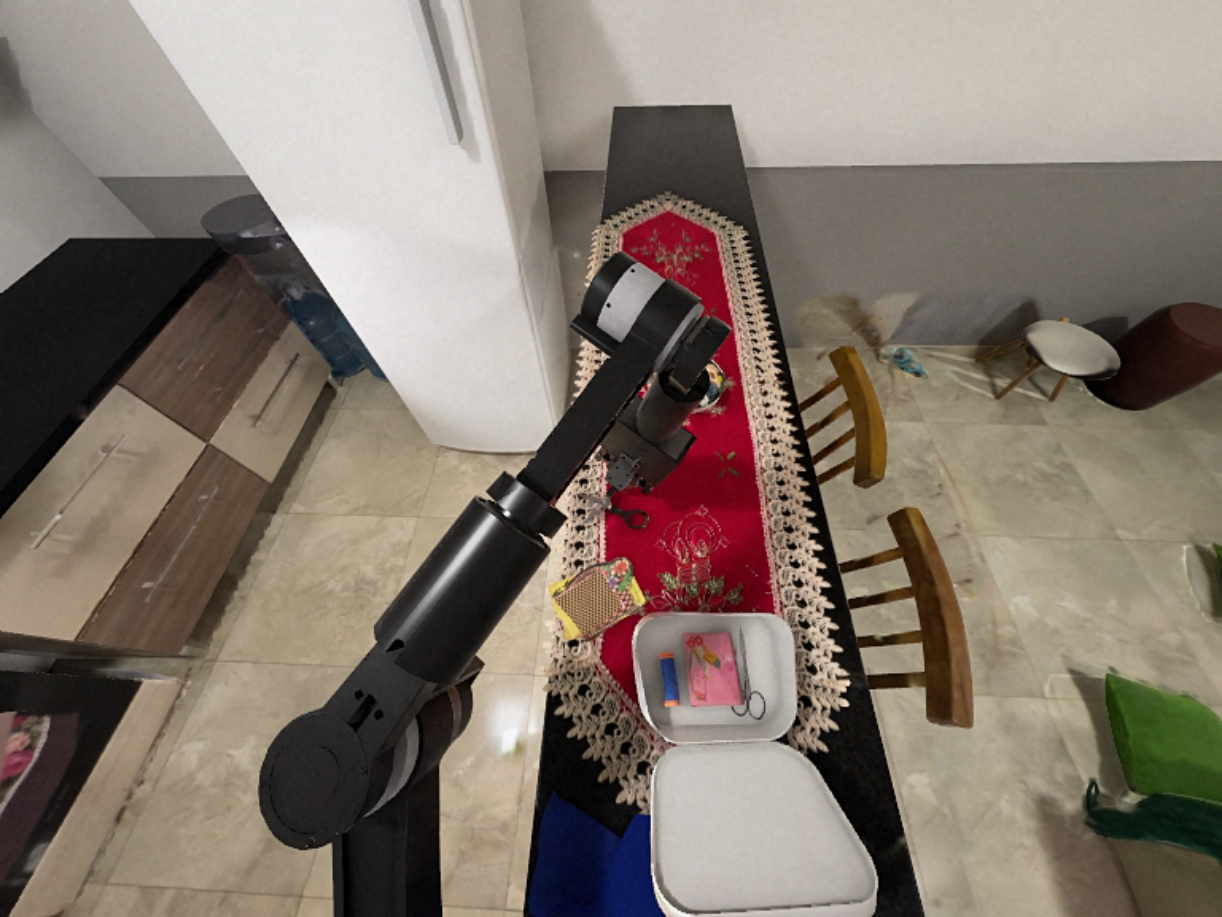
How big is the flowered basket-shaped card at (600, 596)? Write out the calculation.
Actual size: about 10.2 cm
Edge pixels: (569, 616), (632, 576)
Size in the image = sqrt((632 - 569)^2 + (616 - 576)^2) = 75 px
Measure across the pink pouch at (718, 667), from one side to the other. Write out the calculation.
Actual size: about 6.1 cm
Edge pixels: (687, 671), (736, 666)
Size in the image = sqrt((736 - 687)^2 + (671 - 666)^2) = 49 px
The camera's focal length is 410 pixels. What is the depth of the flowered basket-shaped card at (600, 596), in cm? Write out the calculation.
Distance from the camera = focal length * actual size / size in the image = 410 * 10.2 / 75 = 55.8 cm
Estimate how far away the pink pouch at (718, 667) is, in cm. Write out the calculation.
Distance from the camera = focal length * actual size / size in the image = 410 * 6.1 / 49 = 51.0 cm
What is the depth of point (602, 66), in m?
1.387
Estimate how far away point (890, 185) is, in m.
1.631
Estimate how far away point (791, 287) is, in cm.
202.0
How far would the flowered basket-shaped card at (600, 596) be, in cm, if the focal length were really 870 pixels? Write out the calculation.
Distance from the camera = focal length * actual size / size in the image = 870 * 10.2 / 75 = 118.3 cm
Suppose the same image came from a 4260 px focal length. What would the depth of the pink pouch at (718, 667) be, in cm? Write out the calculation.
Distance from the camera = focal length * actual size / size in the image = 4260 * 6.1 / 49 = 530.3 cm
